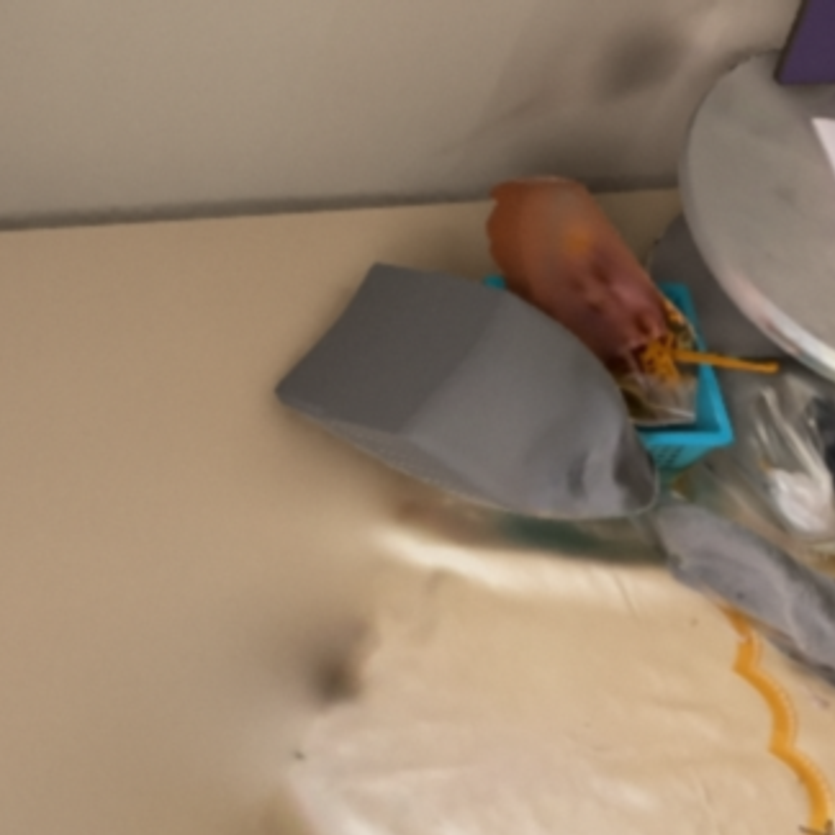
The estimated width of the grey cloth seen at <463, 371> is 0.139 m.
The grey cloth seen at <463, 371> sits 1.077 m from the camera.
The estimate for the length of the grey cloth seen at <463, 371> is 0.259 m.
